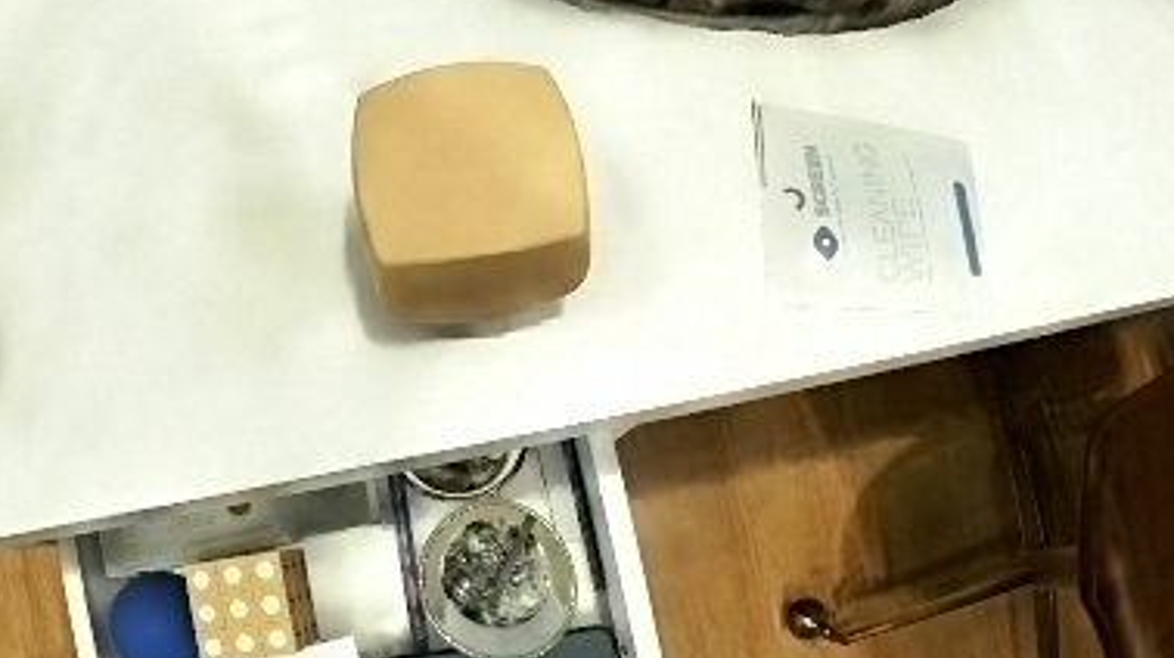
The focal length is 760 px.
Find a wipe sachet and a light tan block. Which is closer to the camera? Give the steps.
Wipe sachet: pixel (852, 225), depth ≈ 20.6 cm
Light tan block: pixel (461, 200), depth ≈ 15.1 cm
Depths: 15.1 < 20.6
Closer: light tan block
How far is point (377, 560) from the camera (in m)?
0.440
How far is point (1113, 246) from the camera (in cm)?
21.2
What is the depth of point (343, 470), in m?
0.198
